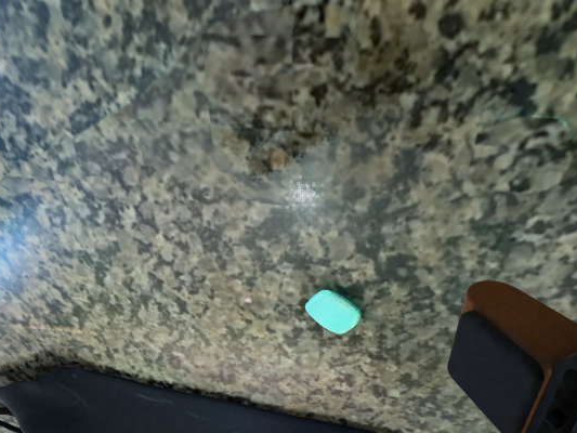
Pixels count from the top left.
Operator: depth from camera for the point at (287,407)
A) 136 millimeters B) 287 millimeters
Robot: B)
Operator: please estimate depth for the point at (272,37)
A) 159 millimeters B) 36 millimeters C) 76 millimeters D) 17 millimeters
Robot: A)
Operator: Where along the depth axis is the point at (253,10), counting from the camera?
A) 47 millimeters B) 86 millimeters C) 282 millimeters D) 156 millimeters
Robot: D)
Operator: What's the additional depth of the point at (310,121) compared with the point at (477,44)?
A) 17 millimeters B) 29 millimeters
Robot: B)
